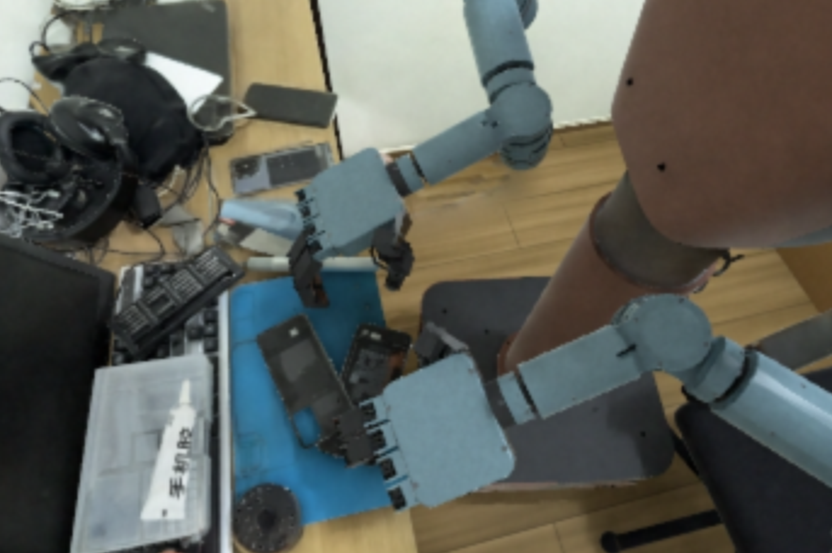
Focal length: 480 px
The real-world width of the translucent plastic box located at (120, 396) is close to 12.6 cm.
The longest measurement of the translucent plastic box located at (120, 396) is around 18.1 cm.
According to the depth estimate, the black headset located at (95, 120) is 66.6 cm from the camera.
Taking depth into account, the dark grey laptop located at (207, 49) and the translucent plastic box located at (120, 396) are 60.1 cm apart.
